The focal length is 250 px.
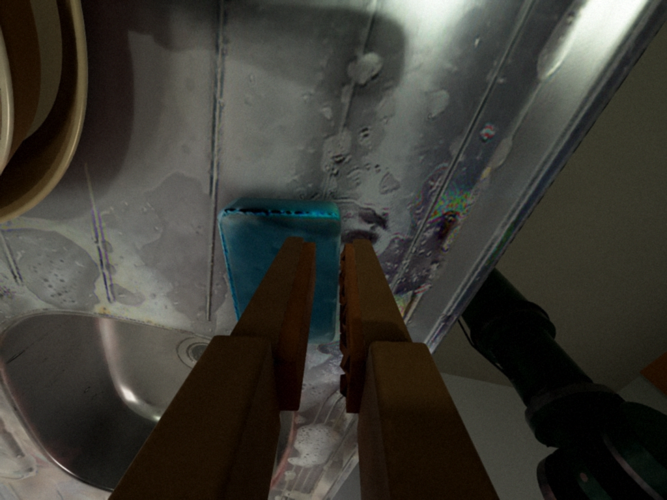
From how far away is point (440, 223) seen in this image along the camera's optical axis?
0.173 m

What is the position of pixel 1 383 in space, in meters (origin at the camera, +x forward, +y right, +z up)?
(0.270, -0.352, -0.142)

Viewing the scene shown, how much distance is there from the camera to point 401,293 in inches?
7.94

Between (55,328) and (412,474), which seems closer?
(412,474)

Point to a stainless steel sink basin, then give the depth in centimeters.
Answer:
(105, 433), 42.5 centimeters

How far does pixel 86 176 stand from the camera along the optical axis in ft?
0.534

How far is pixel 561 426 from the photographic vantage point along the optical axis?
1.113ft

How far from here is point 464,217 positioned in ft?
0.558

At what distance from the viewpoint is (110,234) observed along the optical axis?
182 millimetres

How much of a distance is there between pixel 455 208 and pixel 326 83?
0.357ft

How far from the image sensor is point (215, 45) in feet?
0.424

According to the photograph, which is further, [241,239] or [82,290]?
[82,290]

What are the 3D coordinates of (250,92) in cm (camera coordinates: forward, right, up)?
(13.9, -4.5, 8.6)

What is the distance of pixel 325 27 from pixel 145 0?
8.6 cm

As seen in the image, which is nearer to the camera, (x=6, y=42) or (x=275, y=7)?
(x=6, y=42)

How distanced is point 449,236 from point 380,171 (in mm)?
68

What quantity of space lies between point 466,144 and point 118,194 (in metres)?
0.222

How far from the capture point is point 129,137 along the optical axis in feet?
0.496
